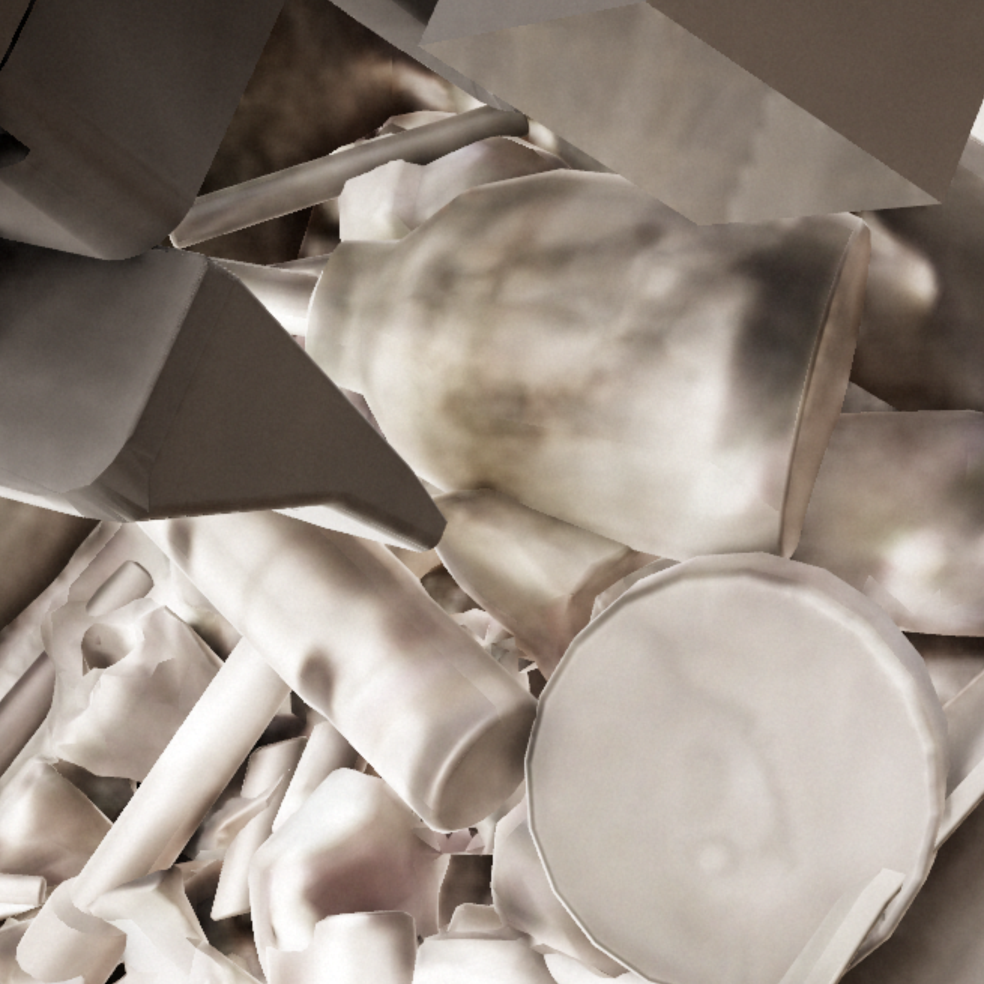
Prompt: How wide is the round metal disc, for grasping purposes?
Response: That'd be about 40 mm.

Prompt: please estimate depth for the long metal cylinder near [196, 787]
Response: I'd estimate 338 mm.

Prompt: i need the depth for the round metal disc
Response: Somewhere near 304 mm.

